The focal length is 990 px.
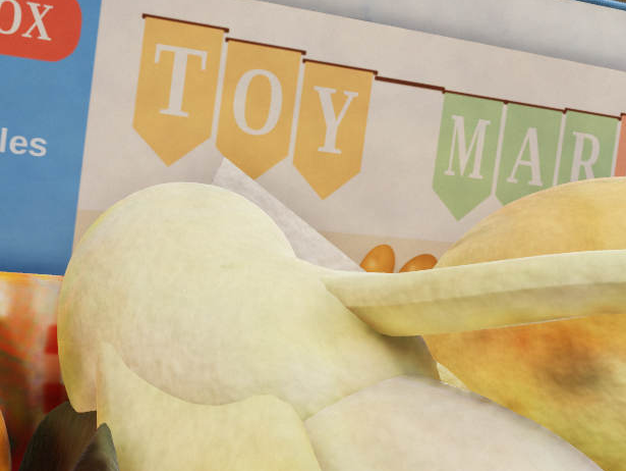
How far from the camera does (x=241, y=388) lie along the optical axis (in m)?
0.12

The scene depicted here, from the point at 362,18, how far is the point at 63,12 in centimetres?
7.3

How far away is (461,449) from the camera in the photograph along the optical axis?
11.6cm

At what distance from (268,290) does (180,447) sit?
0.02 meters

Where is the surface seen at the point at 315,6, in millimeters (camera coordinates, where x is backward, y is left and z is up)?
(-231, 0, 53)

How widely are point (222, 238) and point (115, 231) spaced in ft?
0.06

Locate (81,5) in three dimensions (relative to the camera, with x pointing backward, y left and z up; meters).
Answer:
(-0.204, 0.048, 0.048)

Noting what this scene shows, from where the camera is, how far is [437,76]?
24.3cm

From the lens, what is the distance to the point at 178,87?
0.704 feet

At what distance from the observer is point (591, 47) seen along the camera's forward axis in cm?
26.8

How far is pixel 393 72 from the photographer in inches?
9.36

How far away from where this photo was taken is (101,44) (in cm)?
20.6

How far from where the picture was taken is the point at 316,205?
23.3cm

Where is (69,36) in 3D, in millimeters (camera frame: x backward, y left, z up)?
(-203, 50, 41)

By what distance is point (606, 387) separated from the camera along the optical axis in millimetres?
158

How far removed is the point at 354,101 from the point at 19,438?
0.349 ft
